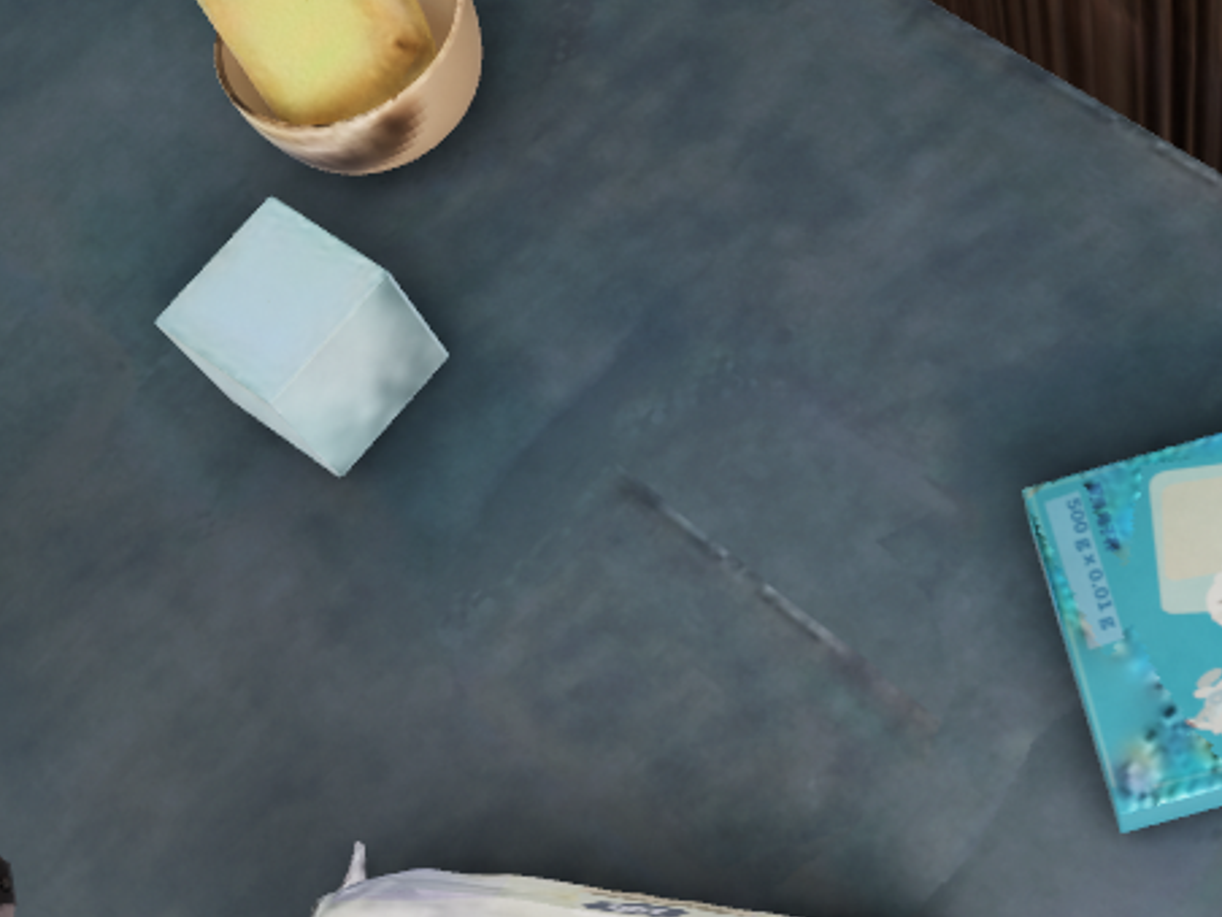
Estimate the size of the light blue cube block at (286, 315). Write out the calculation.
Real size: about 9.6 cm
Edges: (217, 254), (398, 413)
Apparent size = sqrt((398 - 217)^2 + (413 - 254)^2) = 241 px
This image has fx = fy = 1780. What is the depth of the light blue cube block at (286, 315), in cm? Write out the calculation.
Depth = focal length * real size / apparent size = 1780 * 9.6 / 241 = 70.9 cm
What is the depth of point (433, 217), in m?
0.798
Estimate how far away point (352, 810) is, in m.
0.692
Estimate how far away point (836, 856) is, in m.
0.651
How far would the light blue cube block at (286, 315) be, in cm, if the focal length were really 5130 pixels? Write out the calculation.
Depth = focal length * real size / apparent size = 5130 * 9.6 / 241 = 204.3 cm
